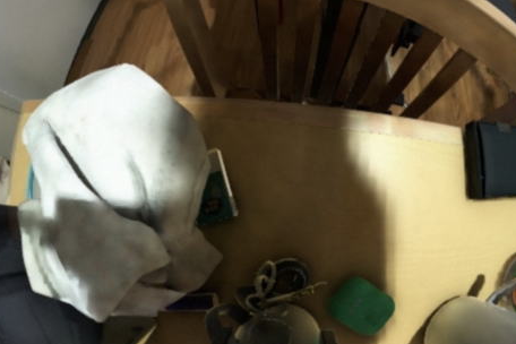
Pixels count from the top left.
### what sideways move puts the gripper in line with the keys, in centimeters? Leave out the unit. Use signs: + is right.
-1.7

### what sideways move puts the gripper in line with point 419,323, in centimeters? Leave out the unit. Use signs: + is right.
13.9

### What distance along the pointing axis separates the jaws from the keys, in centimeters? Leave out the unit.
9.1

### What is the forward (approach-axis) distance from the jaw tips to point 419,323, in centimeters? Leave out the unit.
11.0

